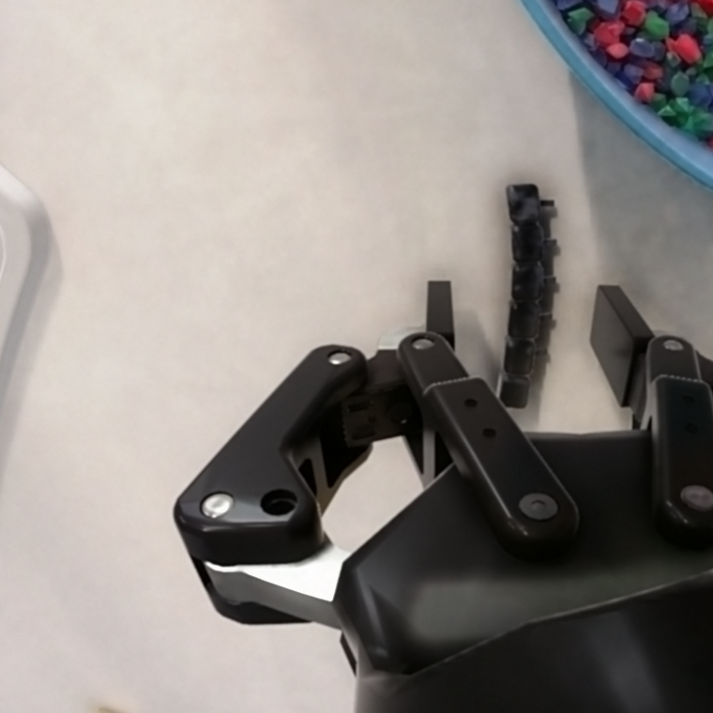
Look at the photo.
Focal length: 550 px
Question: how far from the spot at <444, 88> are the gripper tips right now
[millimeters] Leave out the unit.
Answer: 73

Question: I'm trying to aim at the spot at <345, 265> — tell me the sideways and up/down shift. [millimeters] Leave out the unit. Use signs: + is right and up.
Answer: (-56, 10)

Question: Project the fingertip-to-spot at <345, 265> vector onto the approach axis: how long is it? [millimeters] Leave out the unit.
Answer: 11

